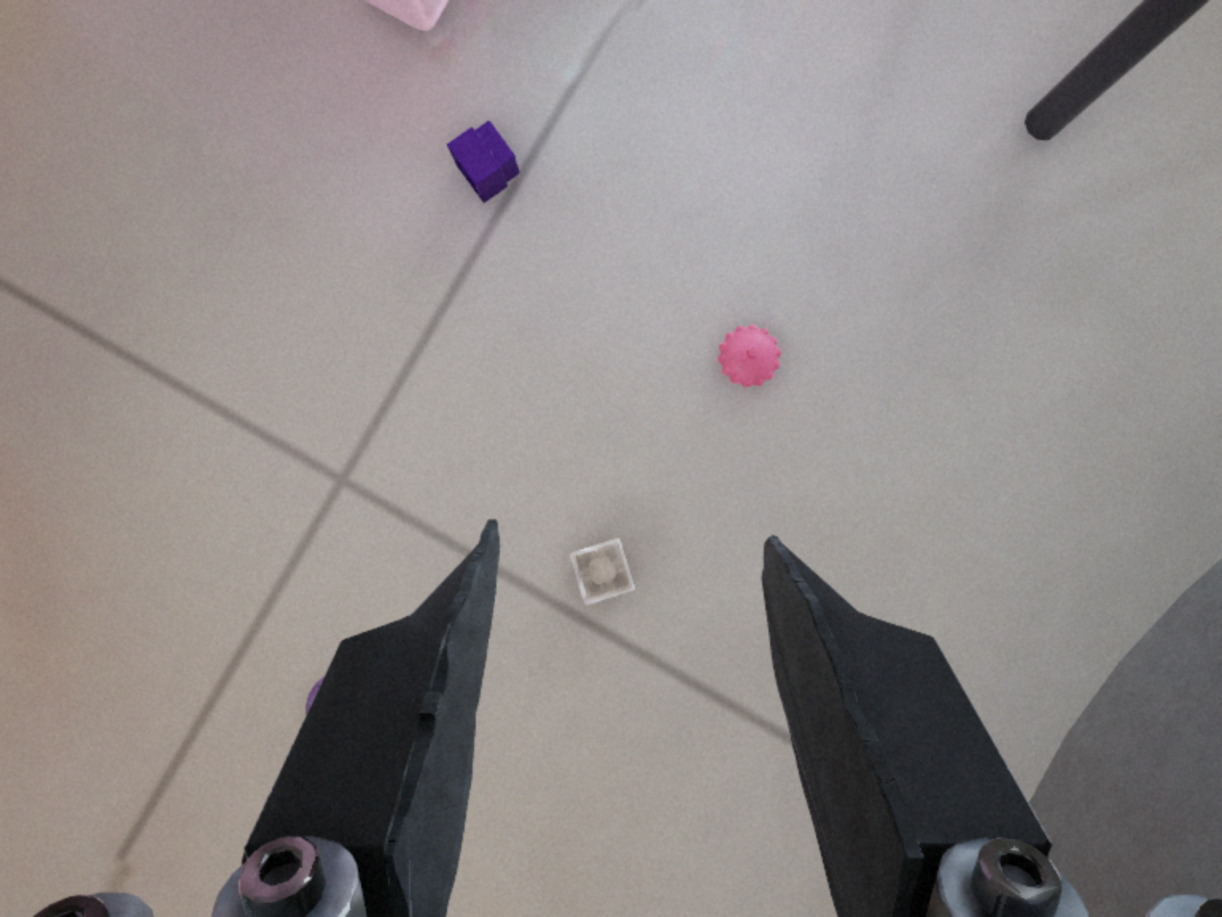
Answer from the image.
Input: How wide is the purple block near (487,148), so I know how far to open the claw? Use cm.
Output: approx. 2.2 cm
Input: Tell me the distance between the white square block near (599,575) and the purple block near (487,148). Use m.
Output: approx. 0.180 m
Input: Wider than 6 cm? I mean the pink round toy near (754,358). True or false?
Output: false
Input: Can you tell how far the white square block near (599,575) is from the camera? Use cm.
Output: approx. 32.2 cm
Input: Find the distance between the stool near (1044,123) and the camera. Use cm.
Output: approx. 33.1 cm
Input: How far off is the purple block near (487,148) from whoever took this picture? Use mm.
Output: approx. 320 mm
